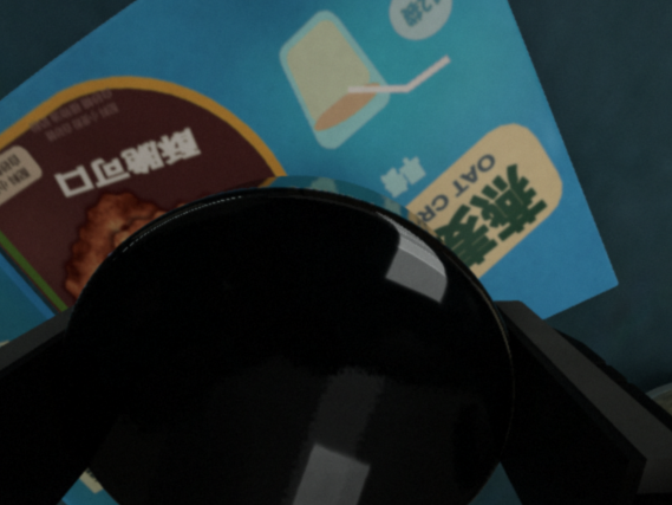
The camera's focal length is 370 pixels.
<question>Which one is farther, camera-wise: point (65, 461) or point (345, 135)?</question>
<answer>The farther one is point (345, 135).</answer>
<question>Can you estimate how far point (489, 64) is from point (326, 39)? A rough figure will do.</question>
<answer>Estimated: 4cm.</answer>
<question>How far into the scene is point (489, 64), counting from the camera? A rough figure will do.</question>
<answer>Maybe 10cm.</answer>
